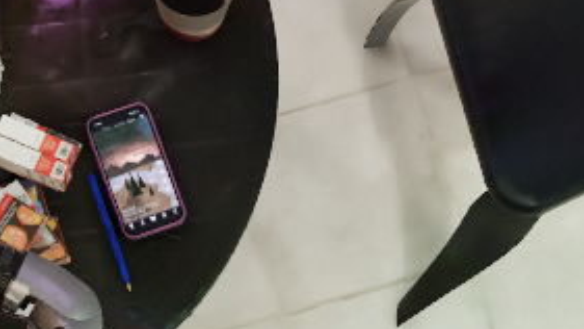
Query: need distance the glass seen at (192,5) to the plastic chair seen at (574,115)
Give it in feet.
Result: 2.1
Query: What is the direct line distance between the purple cased phone seen at (152,203) and the red white pack seen at (32,169), in feet?
Result: 0.5
Query: What's the range from the camera to the glass seen at (192,5), in feet?
Result: 8.0
Query: Camera-to-point at (466,88) range, in feet?
Result: 9.1
